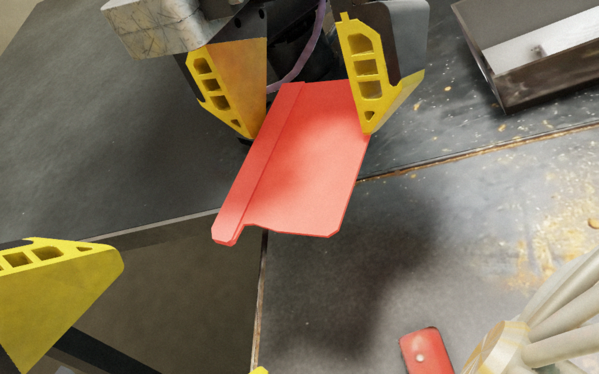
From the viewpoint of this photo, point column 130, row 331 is 162 centimeters away.
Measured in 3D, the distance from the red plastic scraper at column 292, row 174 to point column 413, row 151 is 19 centimeters.
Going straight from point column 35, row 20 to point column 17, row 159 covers 53 centimeters.
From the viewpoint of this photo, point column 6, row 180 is 68 centimeters away.
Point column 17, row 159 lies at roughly 71 centimeters from the camera.
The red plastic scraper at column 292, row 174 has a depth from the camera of 26 centimeters.
